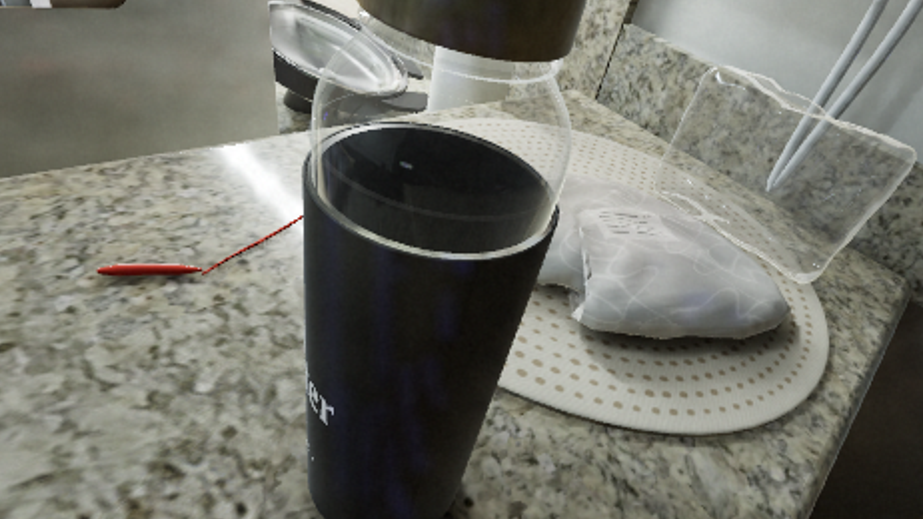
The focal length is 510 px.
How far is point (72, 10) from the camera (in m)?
0.388
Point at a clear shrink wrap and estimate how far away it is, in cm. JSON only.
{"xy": [796, 156], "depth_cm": 42.3}
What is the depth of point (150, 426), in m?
0.239
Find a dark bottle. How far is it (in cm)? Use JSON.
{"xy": [432, 126], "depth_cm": 10.5}
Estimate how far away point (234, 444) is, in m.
0.243
